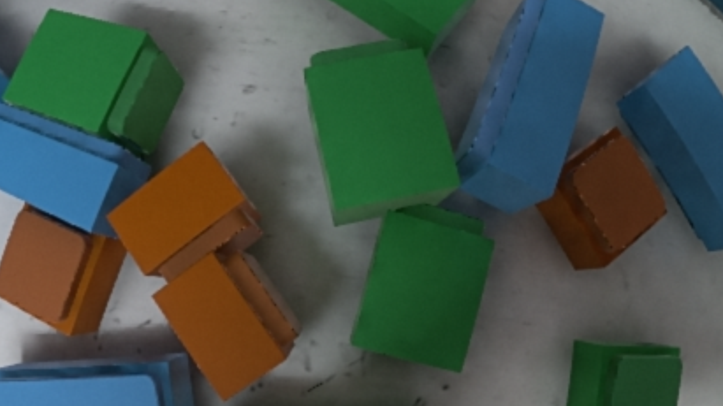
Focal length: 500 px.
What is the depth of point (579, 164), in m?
0.128
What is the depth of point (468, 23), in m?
0.151
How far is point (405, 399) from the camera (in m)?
0.146
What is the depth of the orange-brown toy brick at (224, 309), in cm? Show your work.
Real size ≈ 3.2 cm
Endpoints: (193, 263), (268, 372)
Apparent size = sqrt((268 - 193)^2 + (372 - 263)^2) = 132 px
Distance from the camera = focal length * real size / apparent size = 500 * 3.2 / 132 = 12.1 cm
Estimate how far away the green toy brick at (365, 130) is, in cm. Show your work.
Real size ≈ 3.3 cm
Endpoints: (314, 142), (441, 114)
Apparent size = sqrt((441 - 314)^2 + (142 - 114)^2) = 130 px
Distance from the camera = focal length * real size / apparent size = 500 * 3.3 / 130 = 12.7 cm
